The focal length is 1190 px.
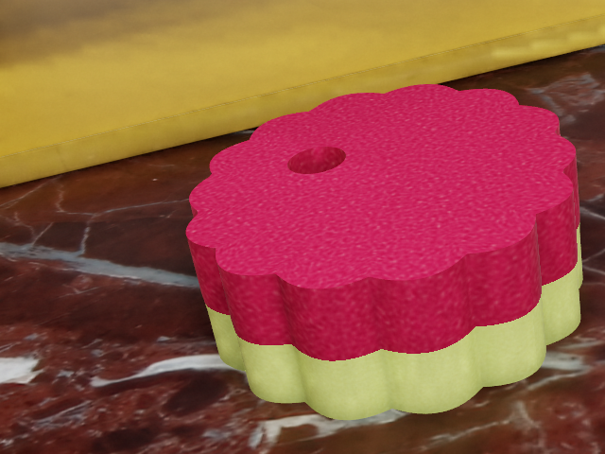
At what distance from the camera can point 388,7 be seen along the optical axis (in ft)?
1.58

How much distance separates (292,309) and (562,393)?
0.07 m

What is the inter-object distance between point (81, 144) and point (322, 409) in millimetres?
178

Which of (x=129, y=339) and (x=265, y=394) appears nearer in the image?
(x=265, y=394)

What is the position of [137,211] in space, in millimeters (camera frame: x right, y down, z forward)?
(-55, -5, 395)

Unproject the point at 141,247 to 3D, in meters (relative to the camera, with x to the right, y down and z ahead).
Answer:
(-0.051, 0.006, 0.373)

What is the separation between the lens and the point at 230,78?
44.6 cm

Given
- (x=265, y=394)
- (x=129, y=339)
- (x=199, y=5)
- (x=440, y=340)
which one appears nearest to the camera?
(x=440, y=340)

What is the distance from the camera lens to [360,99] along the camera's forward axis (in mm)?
348

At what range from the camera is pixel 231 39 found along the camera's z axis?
481mm

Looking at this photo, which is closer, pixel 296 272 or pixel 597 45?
pixel 296 272

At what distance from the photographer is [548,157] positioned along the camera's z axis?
29.8 cm

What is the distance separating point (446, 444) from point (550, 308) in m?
0.04

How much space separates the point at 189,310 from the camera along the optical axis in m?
0.34

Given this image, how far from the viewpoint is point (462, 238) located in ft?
0.89

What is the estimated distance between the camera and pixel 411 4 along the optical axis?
0.48 metres

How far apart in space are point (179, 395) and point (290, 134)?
0.268ft

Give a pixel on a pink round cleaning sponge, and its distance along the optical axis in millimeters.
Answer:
(316, 288), 265 millimeters
